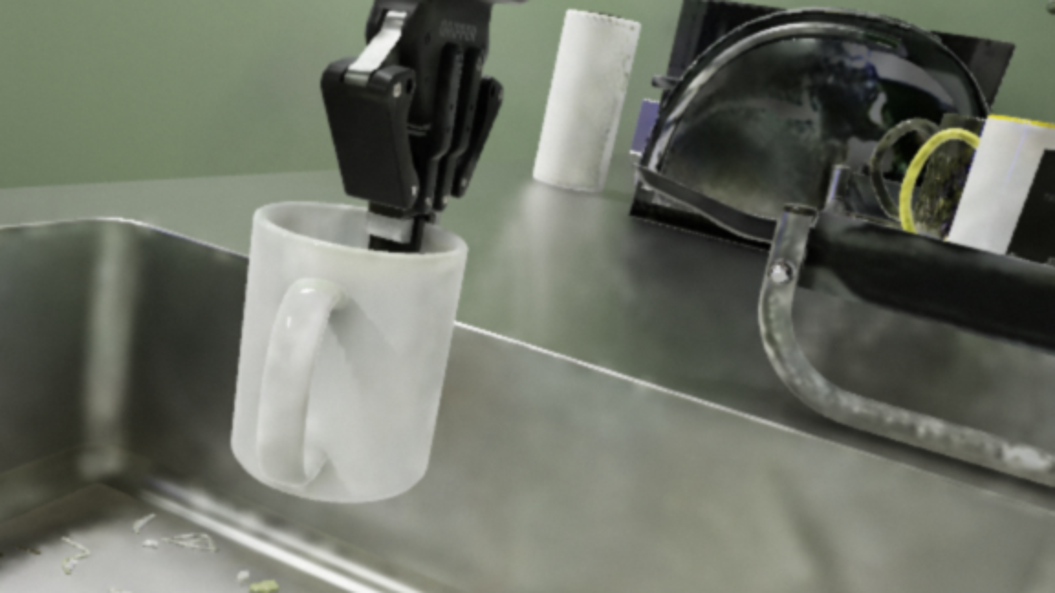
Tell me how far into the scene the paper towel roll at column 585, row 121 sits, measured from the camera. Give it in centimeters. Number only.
108.5
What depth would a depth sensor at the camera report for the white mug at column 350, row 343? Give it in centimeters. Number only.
35.0
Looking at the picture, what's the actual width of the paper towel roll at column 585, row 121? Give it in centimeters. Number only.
8.5
